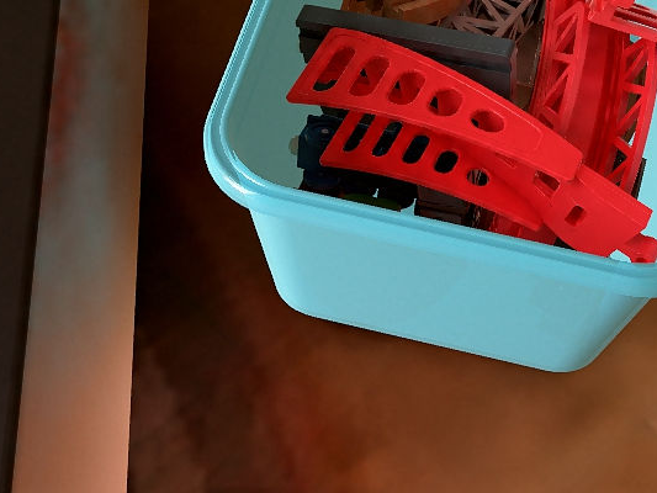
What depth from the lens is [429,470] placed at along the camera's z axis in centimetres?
56.4

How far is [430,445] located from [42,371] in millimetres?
273

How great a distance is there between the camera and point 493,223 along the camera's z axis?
0.571m

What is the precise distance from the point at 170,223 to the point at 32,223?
0.299m

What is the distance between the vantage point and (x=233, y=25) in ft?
2.343

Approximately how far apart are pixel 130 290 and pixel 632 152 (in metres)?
0.244

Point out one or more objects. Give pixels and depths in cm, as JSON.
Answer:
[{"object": "long red bridge ramp", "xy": [499, 143], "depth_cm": 49.5}]

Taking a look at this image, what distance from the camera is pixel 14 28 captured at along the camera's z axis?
1.233 feet

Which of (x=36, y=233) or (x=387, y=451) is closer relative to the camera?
(x=36, y=233)

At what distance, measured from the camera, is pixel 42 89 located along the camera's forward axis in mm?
363

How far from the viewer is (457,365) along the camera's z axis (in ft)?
1.949

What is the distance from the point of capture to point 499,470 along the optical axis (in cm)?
56.4

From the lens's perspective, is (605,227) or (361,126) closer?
(605,227)

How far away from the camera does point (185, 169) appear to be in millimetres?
656

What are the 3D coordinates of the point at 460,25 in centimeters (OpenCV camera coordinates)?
(6.7, -11.3, 60.0)

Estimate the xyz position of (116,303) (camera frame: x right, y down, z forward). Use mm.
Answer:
(-90, 24, 497)

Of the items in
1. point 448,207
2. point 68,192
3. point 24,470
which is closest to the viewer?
point 24,470

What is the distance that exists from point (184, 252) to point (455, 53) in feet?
0.599
